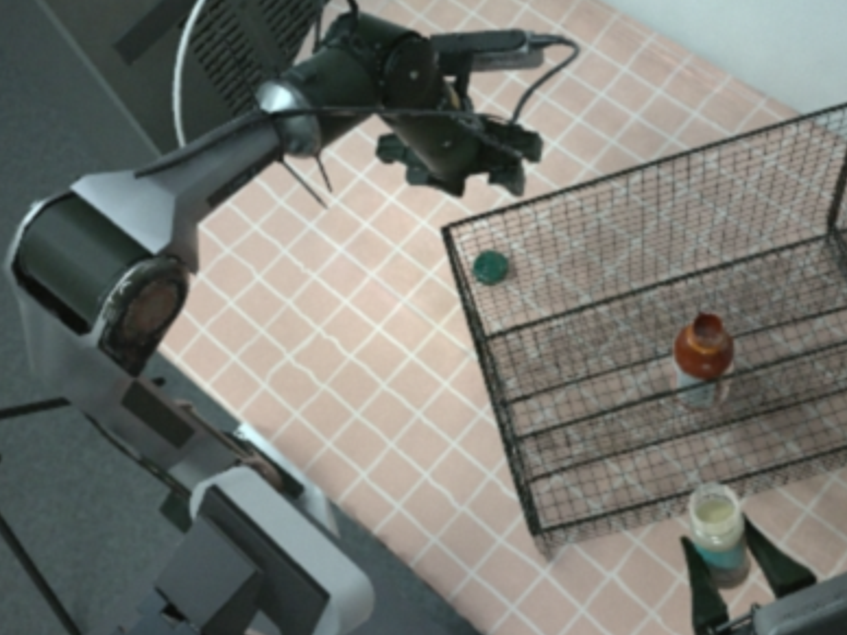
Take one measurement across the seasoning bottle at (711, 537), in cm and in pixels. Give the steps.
Real size ≈ 3.5 cm
Edges: (692, 540), (744, 532)
Size in the image = √((744 - 692)² + (540 - 532)²) = 53 px
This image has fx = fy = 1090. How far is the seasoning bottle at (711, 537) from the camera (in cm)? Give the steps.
Distance = focal length × real size / size in the image = 1090 × 3.5 / 53 = 72.0 cm
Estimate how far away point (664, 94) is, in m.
1.165
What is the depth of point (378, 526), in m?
1.016
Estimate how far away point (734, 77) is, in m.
1.158
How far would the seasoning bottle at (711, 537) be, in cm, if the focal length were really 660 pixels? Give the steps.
Distance = focal length × real size / size in the image = 660 × 3.5 / 53 = 43.6 cm
